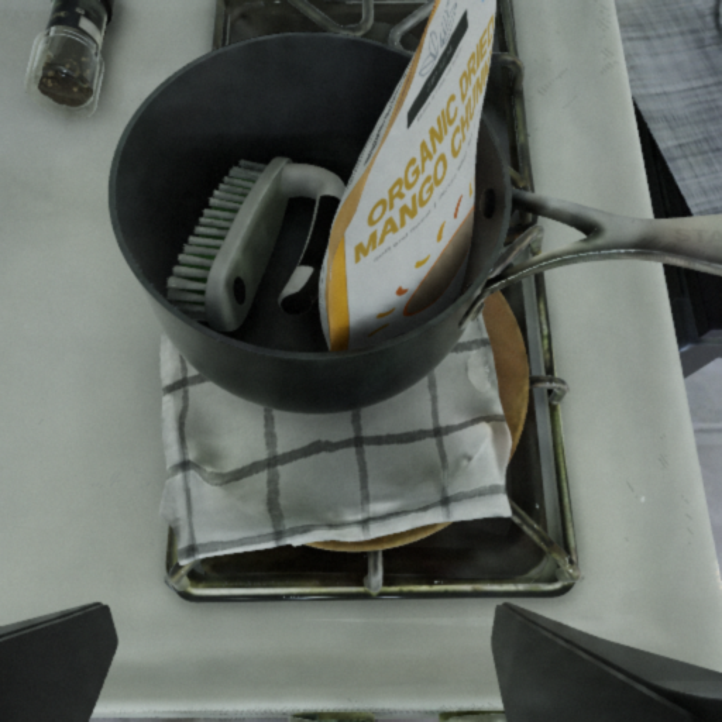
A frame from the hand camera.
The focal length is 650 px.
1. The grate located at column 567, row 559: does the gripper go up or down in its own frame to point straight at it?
Down
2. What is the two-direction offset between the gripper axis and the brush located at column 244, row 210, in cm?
Left by 4.5 cm, then up by 1.8 cm
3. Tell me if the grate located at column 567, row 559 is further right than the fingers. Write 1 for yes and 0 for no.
1
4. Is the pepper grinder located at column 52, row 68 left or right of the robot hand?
Left
